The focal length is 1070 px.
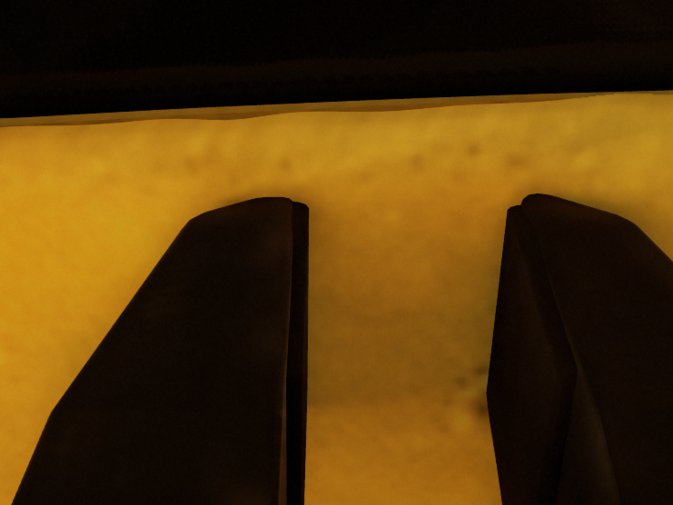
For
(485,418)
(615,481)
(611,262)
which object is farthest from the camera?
(485,418)

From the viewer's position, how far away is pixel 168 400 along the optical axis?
0.07 m

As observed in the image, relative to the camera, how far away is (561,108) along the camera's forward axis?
0.09 m

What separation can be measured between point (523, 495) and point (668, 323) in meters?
0.02

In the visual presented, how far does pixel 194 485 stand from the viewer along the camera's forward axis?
0.202ft

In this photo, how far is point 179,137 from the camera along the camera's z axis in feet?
0.31

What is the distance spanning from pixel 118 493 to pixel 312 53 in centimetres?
5.2

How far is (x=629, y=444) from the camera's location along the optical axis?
0.209 ft

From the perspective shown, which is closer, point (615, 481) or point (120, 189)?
point (615, 481)

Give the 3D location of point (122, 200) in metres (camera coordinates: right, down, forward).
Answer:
(-0.019, -0.005, 0.097)

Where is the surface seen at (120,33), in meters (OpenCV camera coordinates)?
(-0.020, -0.020, 0.099)

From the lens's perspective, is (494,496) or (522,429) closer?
(522,429)

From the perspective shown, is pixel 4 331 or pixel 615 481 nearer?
pixel 615 481

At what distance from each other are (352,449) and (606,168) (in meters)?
0.04

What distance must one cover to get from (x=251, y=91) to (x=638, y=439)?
0.05 meters

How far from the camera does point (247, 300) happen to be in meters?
0.08

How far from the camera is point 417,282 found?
0.333ft

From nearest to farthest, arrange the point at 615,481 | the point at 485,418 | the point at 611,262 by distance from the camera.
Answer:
the point at 615,481 → the point at 611,262 → the point at 485,418

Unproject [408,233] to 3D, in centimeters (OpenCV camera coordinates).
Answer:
(0.7, -0.2, 9.9)

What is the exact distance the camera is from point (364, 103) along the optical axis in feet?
0.33

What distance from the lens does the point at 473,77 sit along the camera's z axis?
3.99 inches

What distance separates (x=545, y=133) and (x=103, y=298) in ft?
0.14
